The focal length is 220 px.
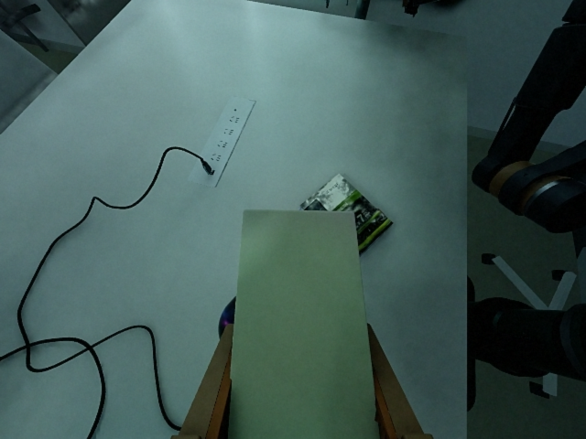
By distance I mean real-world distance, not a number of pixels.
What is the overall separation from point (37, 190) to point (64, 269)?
0.22m

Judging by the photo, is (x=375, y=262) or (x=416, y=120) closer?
(x=375, y=262)

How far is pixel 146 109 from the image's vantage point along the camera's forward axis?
594 mm

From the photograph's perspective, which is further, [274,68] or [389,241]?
[274,68]

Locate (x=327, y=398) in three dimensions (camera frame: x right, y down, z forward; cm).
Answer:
(1.0, 5.2, 6.4)

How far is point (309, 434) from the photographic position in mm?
62

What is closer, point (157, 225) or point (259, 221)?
point (259, 221)

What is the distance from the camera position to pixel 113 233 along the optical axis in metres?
0.47

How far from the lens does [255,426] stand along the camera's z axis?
0.208ft

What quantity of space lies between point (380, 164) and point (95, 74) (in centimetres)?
85.0

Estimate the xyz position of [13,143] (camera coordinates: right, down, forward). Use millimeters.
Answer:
(-709, -194, 555)

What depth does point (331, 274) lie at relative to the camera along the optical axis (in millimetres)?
77

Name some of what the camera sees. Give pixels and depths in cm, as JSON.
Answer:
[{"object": "black cable", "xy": [32, 369], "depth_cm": 34.3}]

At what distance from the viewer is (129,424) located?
0.35 meters

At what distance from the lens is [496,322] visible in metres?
0.43

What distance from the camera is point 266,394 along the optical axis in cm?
6.5

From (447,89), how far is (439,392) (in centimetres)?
73.0

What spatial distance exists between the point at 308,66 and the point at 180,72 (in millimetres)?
376
